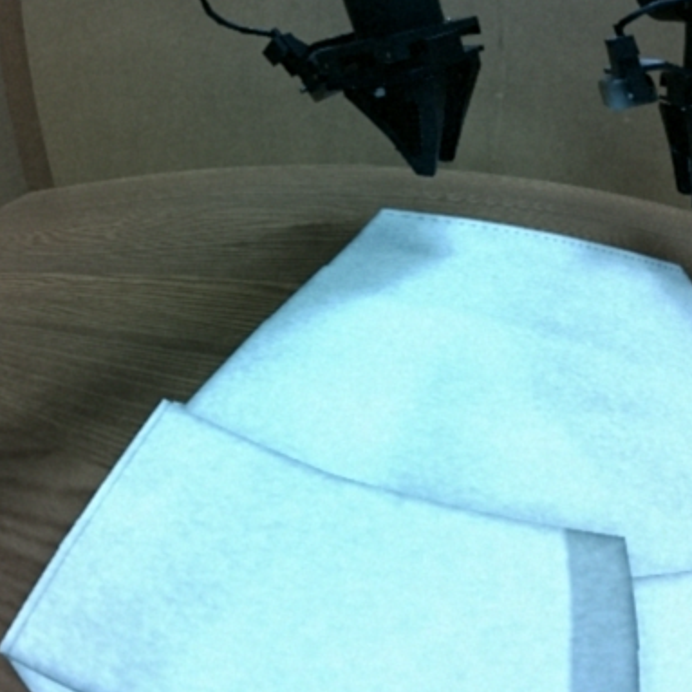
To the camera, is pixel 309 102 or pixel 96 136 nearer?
pixel 309 102

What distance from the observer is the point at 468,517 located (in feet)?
0.386

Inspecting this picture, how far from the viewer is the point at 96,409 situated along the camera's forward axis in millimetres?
172

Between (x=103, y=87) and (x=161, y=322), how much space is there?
0.593 metres

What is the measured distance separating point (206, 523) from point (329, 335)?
0.115 m

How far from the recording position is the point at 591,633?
0.080 m

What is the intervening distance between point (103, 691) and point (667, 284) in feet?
1.279

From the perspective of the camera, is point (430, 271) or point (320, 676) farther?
point (430, 271)

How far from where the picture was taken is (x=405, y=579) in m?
0.103

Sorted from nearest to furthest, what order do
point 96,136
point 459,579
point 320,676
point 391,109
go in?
point 320,676, point 459,579, point 391,109, point 96,136

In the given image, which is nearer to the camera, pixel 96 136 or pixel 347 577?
pixel 347 577

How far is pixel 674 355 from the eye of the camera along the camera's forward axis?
0.624 feet

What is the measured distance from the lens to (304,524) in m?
0.120

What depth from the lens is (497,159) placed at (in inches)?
20.19

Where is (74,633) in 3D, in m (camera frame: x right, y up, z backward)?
(-0.076, -0.084, -0.083)

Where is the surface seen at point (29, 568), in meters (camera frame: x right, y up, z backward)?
(-0.110, -0.080, -0.104)

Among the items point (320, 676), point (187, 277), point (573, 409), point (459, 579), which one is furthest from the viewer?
point (187, 277)

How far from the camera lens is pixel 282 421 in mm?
162

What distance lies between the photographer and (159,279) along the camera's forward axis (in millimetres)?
280

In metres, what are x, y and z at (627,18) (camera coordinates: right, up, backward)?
(0.198, 0.218, -0.179)

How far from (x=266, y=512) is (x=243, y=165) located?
0.583 metres

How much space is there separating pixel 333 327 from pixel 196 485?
0.110 m

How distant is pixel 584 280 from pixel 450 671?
0.257m
